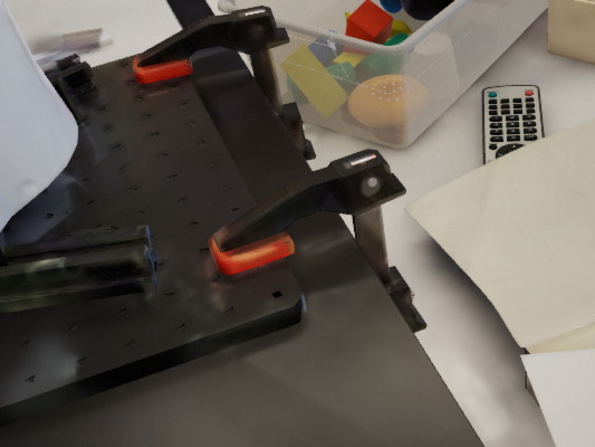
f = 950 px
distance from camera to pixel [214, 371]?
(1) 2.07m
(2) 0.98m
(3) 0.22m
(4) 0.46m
(4)
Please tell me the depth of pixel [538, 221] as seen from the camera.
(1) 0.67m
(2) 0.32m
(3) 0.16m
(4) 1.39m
(1)
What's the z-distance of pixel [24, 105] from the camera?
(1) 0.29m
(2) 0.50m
(2)
